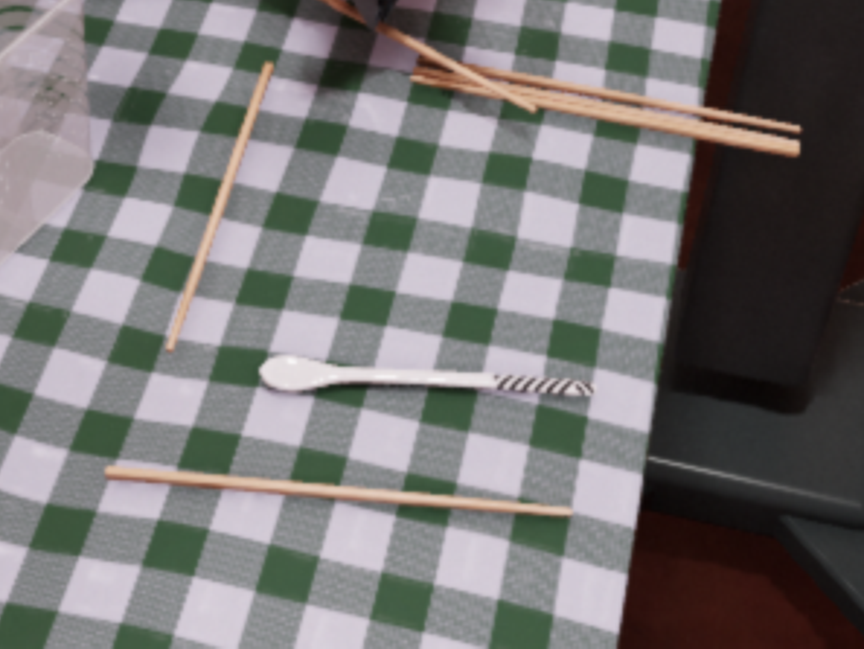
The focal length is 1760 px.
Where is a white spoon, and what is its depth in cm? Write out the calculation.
Pixel: (289, 373)
Edge pixels: (259, 371), (535, 377)
Apparent size = sqrt((535 - 259)^2 + (377 - 371)^2) = 276 px
Real size ≈ 15.0 cm
Depth = focal length * real size / apparent size = 1760 * 15.0 / 276 = 95.7 cm
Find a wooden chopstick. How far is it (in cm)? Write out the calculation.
Pixel: (231, 481)
Edge pixels: (105, 472), (572, 513)
Apparent size = sqrt((572 - 105)^2 + (513 - 472)^2) = 469 px
Real size ≈ 24.2 cm
Depth = focal length * real size / apparent size = 1760 * 24.2 / 469 = 90.8 cm
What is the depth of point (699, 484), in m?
1.605
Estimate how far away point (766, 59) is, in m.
1.354
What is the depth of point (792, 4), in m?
1.312
